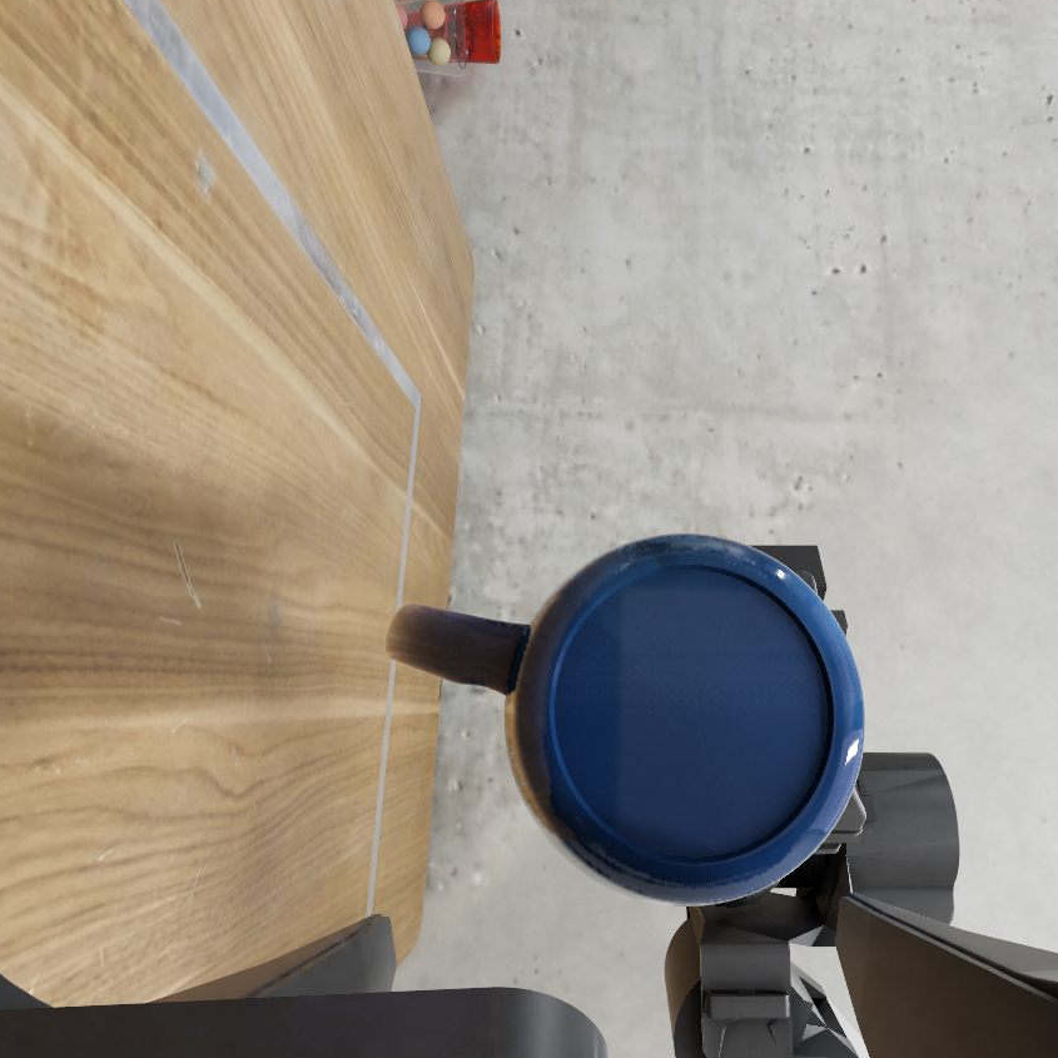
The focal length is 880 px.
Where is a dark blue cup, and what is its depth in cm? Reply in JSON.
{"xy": [672, 753], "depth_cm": 16.6}
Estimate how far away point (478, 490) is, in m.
1.004
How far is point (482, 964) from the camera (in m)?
0.855
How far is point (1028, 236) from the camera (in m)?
1.131
